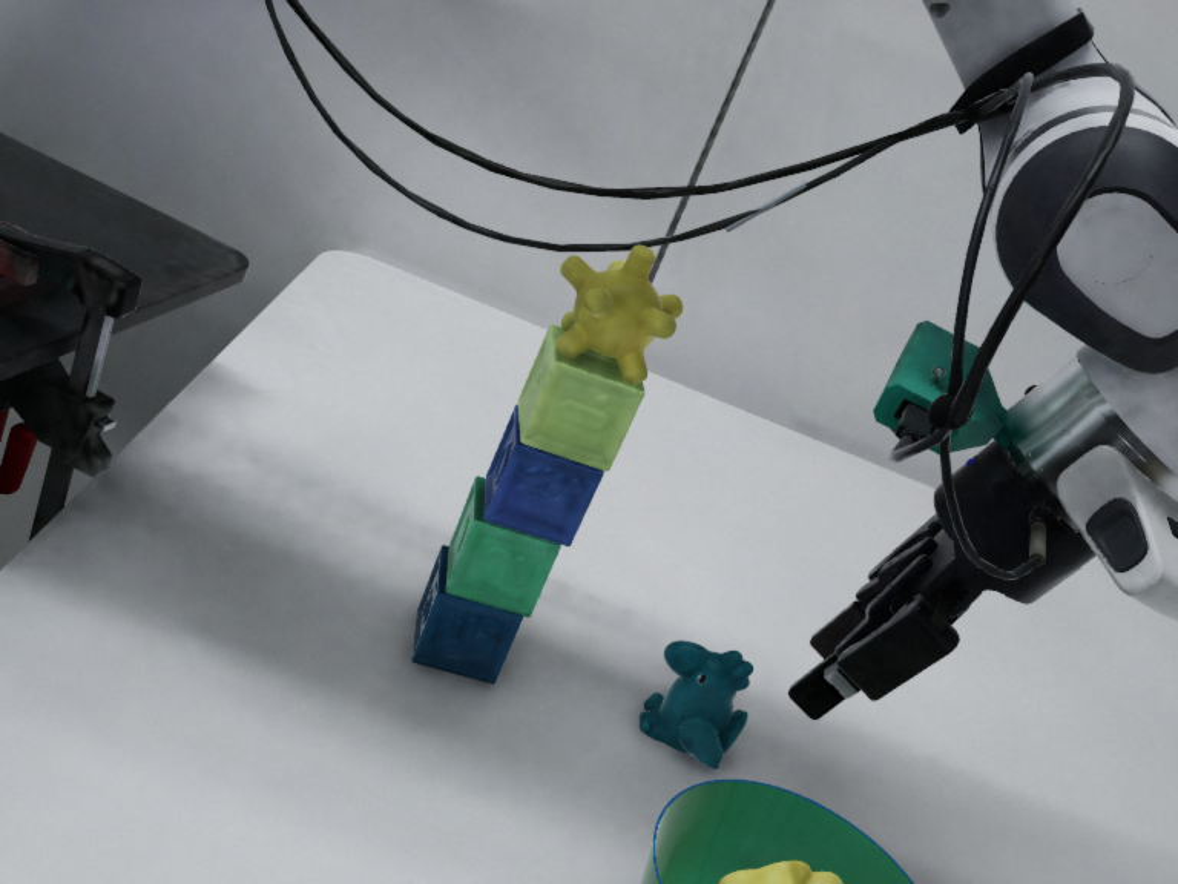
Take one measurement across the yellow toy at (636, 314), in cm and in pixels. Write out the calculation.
Actual size: about 6.2 cm
Edges: (573, 310), (679, 317)
Apparent size = sqrt((679 - 573)^2 + (317 - 310)^2) = 106 px
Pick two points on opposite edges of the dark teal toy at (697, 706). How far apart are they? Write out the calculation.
Actual size: about 6.7 cm
Edges: (680, 751), (718, 652)
Apparent size = sqrt((718 - 680)^2 + (751 - 652)^2) = 106 px
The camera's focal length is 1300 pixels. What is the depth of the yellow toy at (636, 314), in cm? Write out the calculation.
Depth = focal length * actual size / apparent size = 1300 * 6.2 / 106 = 76.0 cm
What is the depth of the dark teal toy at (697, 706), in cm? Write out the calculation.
Depth = focal length * actual size / apparent size = 1300 * 6.7 / 106 = 82.2 cm
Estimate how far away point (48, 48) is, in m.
1.283
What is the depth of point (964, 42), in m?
0.644
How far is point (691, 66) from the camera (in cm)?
123.4
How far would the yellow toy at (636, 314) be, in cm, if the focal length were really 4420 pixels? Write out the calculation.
Depth = focal length * actual size / apparent size = 4420 * 6.2 / 106 = 258.5 cm
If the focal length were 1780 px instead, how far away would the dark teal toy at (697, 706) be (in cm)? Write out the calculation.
Depth = focal length * actual size / apparent size = 1780 * 6.7 / 106 = 112.5 cm
